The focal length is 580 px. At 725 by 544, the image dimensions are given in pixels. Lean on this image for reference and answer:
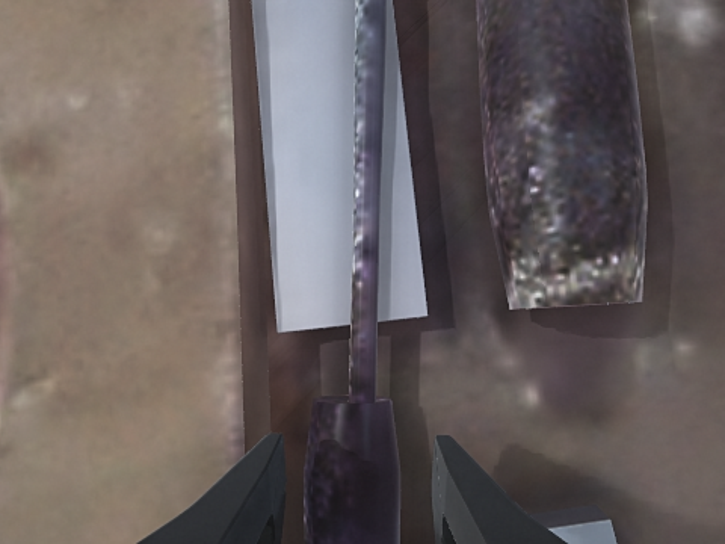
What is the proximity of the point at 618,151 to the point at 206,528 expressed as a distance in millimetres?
95

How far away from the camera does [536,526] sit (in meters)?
0.07

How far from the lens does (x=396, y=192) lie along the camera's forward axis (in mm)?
131

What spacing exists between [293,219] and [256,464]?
0.193ft

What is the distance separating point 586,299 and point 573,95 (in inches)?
1.52

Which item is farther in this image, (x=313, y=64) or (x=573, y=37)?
(x=313, y=64)

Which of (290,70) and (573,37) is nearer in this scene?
(573,37)

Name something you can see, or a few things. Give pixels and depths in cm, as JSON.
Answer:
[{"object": "dark purple screwdriver", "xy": [339, 460], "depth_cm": 11.9}]

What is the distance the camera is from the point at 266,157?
13.4 cm

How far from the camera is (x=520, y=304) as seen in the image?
0.12 metres

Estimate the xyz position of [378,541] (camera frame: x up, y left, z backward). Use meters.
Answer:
(-0.055, -0.003, -0.118)

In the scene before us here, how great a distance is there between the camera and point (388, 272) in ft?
0.42

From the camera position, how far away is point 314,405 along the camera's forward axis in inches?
4.95

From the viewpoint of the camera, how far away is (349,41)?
0.14 metres

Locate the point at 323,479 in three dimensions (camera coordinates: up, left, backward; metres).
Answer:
(-0.043, 0.008, -0.119)

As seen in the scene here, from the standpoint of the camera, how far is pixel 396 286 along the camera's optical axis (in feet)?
0.42

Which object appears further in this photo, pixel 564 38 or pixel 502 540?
pixel 564 38
